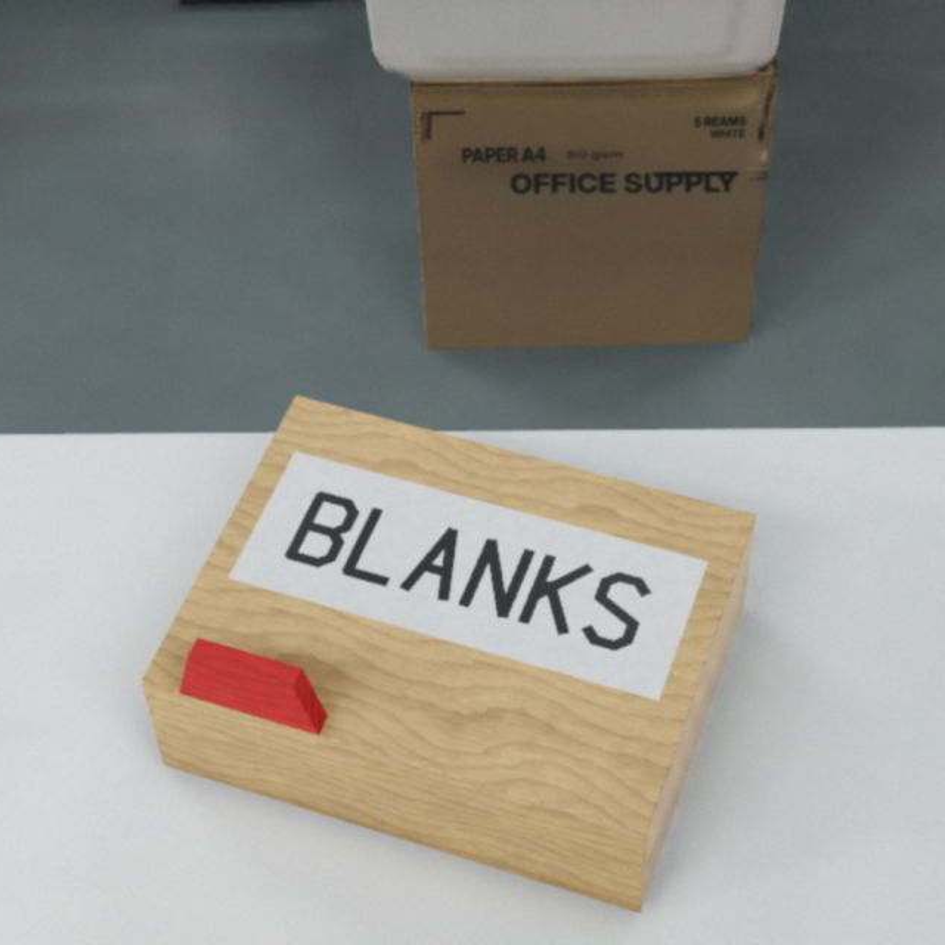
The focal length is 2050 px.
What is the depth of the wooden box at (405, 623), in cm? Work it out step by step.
Physical span ≈ 15.6 cm
Endpoints: (206, 561), (705, 716)
Span in the image = √((705 − 206)² + (716 − 561)²) = 523 px
Distance from the camera = focal length × physical span ÷ span in the image = 2050 × 15.6 ÷ 523 = 61.1 cm
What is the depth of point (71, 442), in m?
0.712
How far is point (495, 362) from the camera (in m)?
1.875
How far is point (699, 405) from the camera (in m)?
1.835
